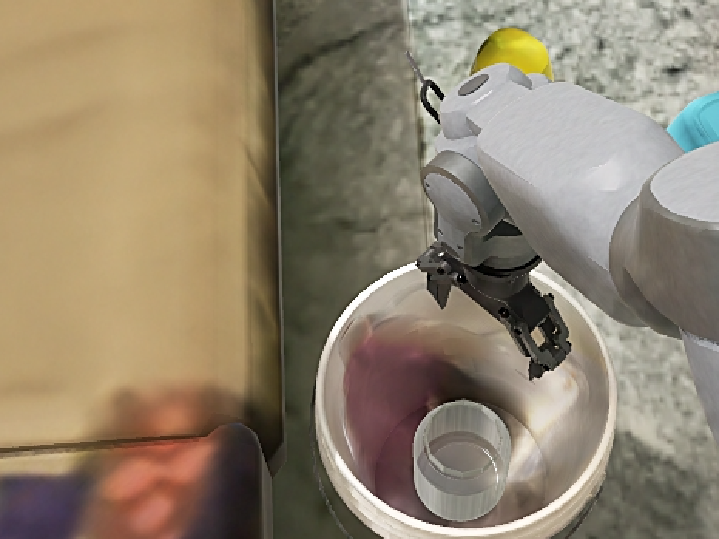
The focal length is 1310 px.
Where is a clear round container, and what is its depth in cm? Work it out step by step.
Position in the image: (462, 487)
Edges: (413, 461), (510, 461)
Size in the image = 510 - 413 = 97 px
Real size ≈ 9.0 cm
Distance = focal length × real size / size in the image = 1310 × 9.0 / 97 = 121.5 cm
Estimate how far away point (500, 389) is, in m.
1.32
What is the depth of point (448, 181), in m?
0.80
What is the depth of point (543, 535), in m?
1.10
